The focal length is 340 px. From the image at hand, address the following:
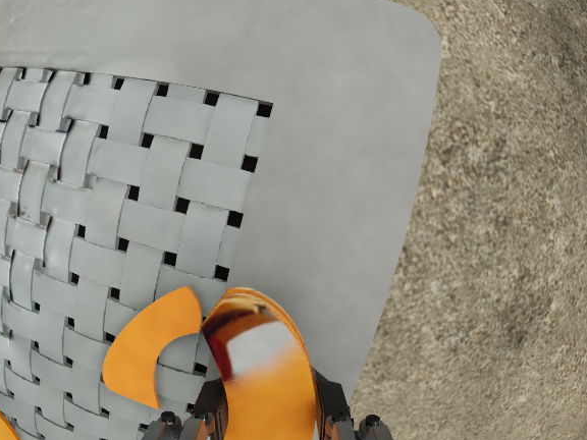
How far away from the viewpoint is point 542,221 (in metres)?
0.588

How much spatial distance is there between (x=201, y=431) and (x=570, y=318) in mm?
881

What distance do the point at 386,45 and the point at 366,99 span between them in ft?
0.137

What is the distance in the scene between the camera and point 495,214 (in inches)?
22.92

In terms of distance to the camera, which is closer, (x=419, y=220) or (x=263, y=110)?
(x=263, y=110)

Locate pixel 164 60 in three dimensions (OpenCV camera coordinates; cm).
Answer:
(-8.1, -10.1, 18.6)

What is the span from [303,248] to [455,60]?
0.589 metres

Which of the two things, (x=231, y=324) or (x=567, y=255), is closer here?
(x=231, y=324)

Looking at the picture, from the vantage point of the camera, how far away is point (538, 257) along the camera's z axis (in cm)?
59.1

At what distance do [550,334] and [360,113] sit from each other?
30.46 inches

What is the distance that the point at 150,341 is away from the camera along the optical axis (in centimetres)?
18.9

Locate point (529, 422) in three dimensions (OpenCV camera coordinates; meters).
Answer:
(0.616, 0.518, 0.614)

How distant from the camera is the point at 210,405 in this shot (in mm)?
125

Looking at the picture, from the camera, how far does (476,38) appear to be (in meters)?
0.565

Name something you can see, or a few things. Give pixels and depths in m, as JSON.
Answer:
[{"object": "orange curved scale", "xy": [251, 371], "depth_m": 0.135}]

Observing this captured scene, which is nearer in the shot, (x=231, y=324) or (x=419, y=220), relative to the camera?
(x=231, y=324)

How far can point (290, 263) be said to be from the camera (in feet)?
0.639

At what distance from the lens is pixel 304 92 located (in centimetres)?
19.0
